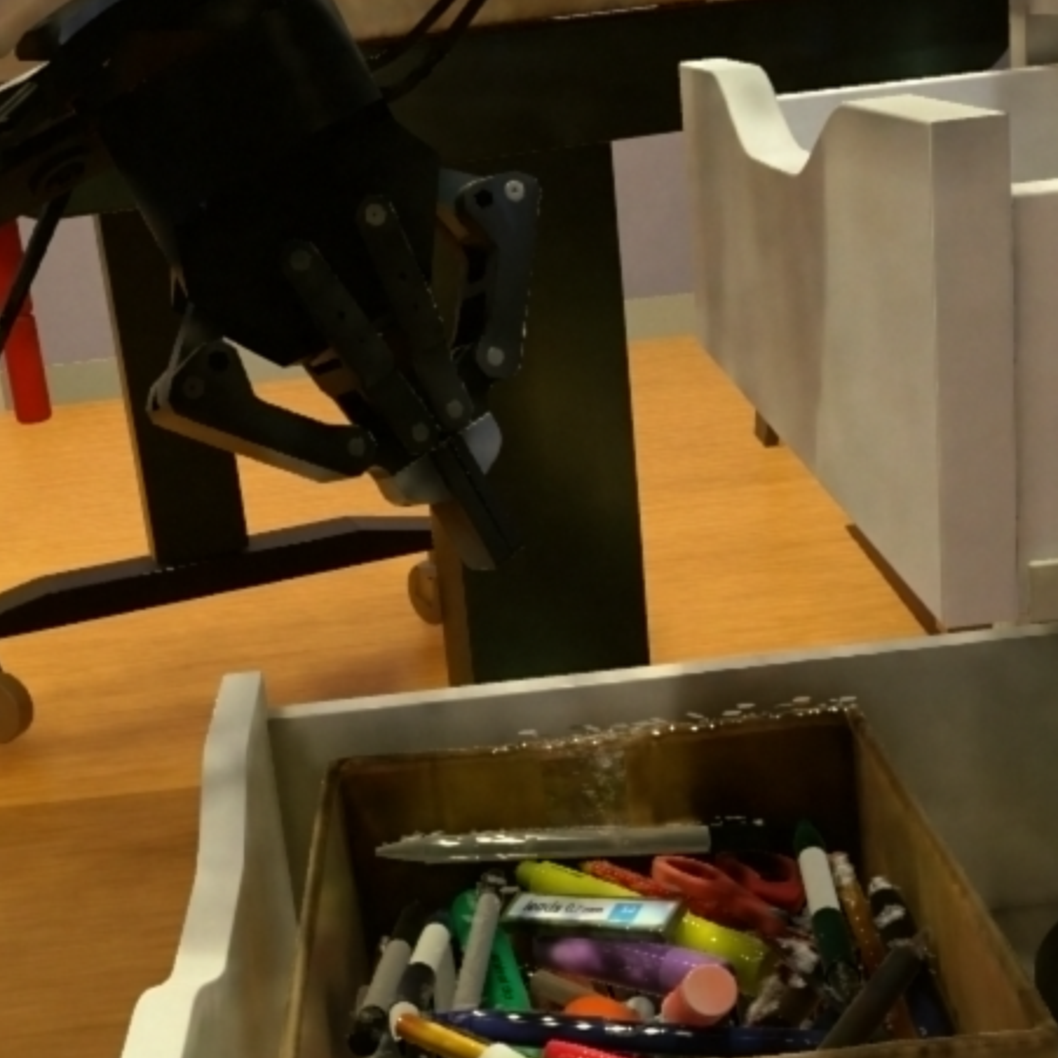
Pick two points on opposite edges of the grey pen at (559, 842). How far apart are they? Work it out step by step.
True size ≈ 14.5 cm
Edge pixels: (378, 849), (769, 835)
Size in the image = sqrt((769 - 378)^2 + (849 - 835)^2) = 391 px
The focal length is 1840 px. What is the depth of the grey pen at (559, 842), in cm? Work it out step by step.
Depth = focal length * true size / size in the image = 1840 * 14.5 / 391 = 68.2 cm
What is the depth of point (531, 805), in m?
0.69
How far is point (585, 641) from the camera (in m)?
0.99
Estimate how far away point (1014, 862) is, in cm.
73.2
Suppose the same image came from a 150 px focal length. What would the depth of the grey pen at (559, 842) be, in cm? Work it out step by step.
Depth = focal length * true size / size in the image = 150 * 14.5 / 391 = 5.6 cm
